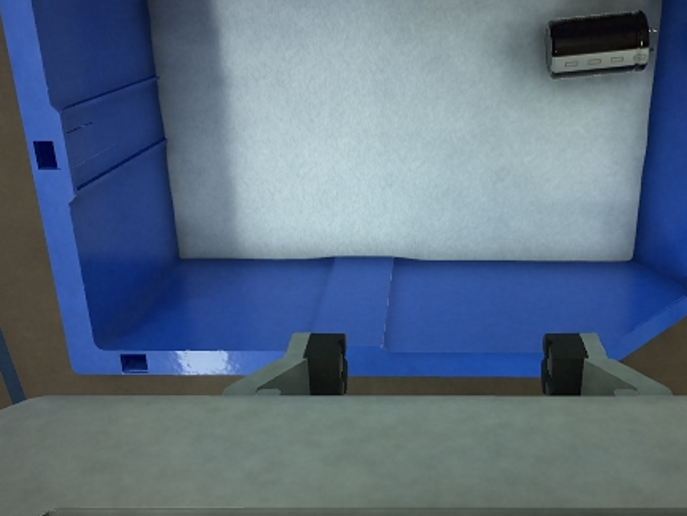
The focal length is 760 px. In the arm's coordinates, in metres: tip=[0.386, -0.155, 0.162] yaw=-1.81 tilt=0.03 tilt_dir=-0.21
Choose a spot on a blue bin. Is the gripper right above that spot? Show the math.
Blue bin: at (465, 305)
Where the gripper would land: (438, 170)
Offset right in the image ≈ 0.014 m
Offset up in the image ≈ -0.055 m
Image right, in the arm's axes = (cos(yaw), sin(yaw)) = (cos(-1.81), sin(-1.81)) = (-0.237, -0.972)
Image up, in the arm's axes = (-sin(yaw), cos(yaw)) = (0.972, -0.237)
Move = offset right × image right + offset up × image up = 0.014 × (-0.237, -0.972) + (-0.055) × (0.972, -0.237) = (-0.057, -0.001) m
Target = tip + move = (0.386, -0.155) + (-0.057, -0.001) = (0.329, -0.156) m
Length of the move = √((-0.057)² + (-0.001)²) = 0.057 m
Lined up (within 0.02 m)? 0.057 ≥ 0.02, so no
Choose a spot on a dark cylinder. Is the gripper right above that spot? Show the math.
Dark cylinder: at (565, 46)
Where the gripper would land: (438, 170)
Offset right in the image ≈ 0.061 m
Offset up in the image ≈ 0.068 m
Image right, in the arm's axes = (cos(yaw), sin(yaw)) = (cos(-1.81), sin(-1.81)) = (-0.237, -0.972)
Image up, in the arm's axes = (-sin(yaw), cos(yaw)) = (0.972, -0.237)
Move = offset right × image right + offset up × image up = 0.061 × (-0.237, -0.972) + 0.068 × (0.972, -0.237) = (0.052, -0.075) m
Target = tip + move = (0.386, -0.155) + (0.052, -0.075) = (0.438, -0.230) m
Length of the move = √(0.052² + (-0.075)²) = 0.091 m
Lined up (within 0.02 m)? 0.091 ≥ 0.02, so no
